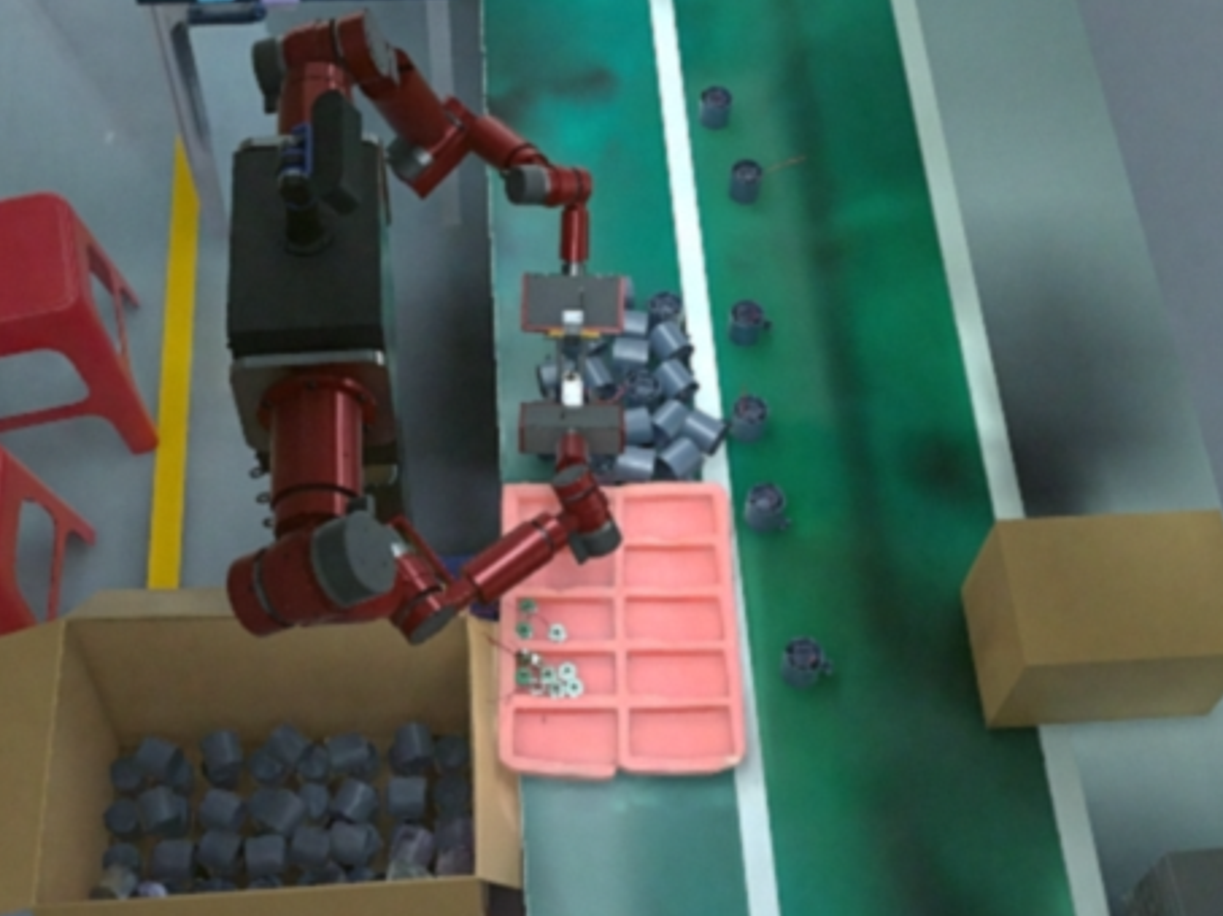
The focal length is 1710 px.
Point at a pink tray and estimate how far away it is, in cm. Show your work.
Pixel: (638, 666)
Opposite edges: (499, 639), (736, 625)
Size in the image = √((736 − 499)² + (639 − 625)²) = 237 px
True size ≈ 32.9 cm
Distance = focal length × true size ÷ size in the image = 1710 × 32.9 ÷ 237 = 237.4 cm
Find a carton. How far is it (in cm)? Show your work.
Pixel: (1167, 590)
Opposite edges: (1105, 513), (1117, 720)
Size in the image = √((1117 − 1105)² + (720 − 513)²) = 207 px
True size ≈ 28.6 cm
Distance = focal length × true size ÷ size in the image = 1710 × 28.6 ÷ 207 = 236.3 cm
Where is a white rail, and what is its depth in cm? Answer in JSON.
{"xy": [670, 93], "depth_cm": 297.2}
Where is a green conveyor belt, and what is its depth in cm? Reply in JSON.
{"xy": [881, 776], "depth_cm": 228.4}
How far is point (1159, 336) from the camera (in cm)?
270.0
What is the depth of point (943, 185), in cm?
286.3
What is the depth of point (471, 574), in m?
2.22
